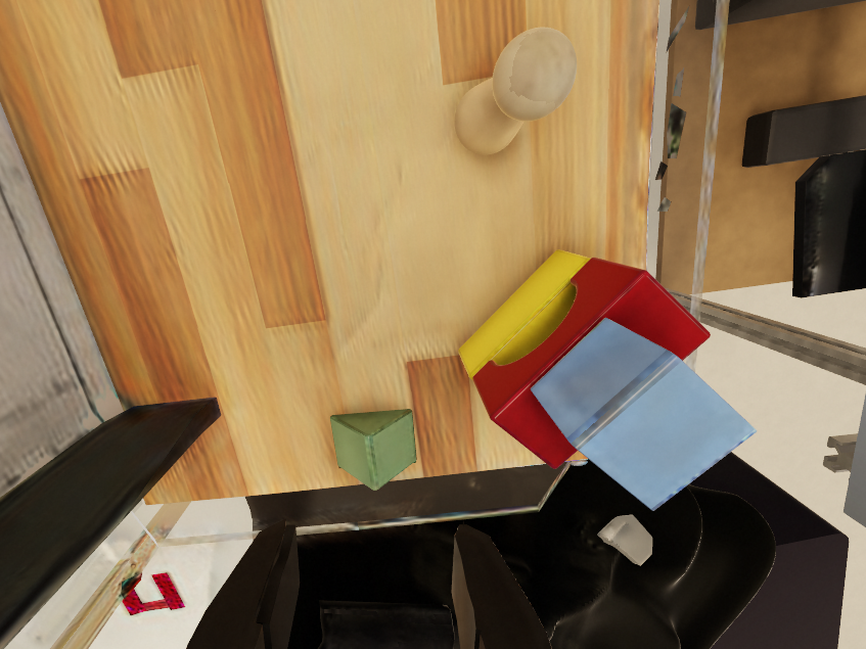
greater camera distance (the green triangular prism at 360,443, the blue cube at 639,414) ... The green triangular prism
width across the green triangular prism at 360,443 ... 0.04 m
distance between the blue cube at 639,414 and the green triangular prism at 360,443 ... 0.11 m
